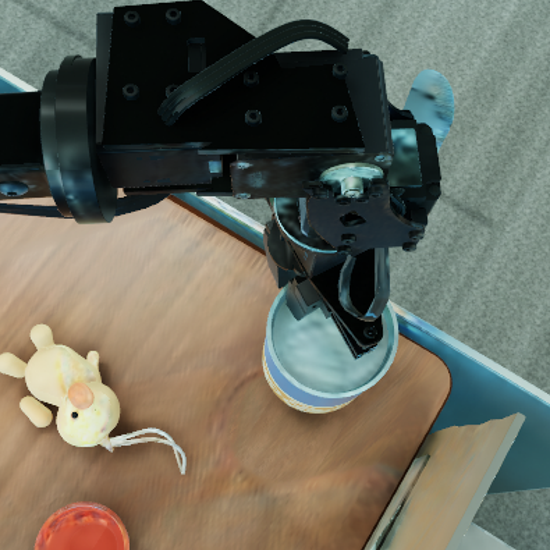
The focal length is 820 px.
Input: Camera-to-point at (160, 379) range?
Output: 47.2 cm
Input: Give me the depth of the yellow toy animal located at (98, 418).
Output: 43.6 cm
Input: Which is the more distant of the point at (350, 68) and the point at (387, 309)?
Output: The point at (387, 309)
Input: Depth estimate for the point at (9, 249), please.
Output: 49.2 cm
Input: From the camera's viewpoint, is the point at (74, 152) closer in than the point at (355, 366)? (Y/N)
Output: Y
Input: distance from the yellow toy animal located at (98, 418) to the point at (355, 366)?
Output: 14.2 cm
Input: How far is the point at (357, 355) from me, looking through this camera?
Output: 35.1 cm
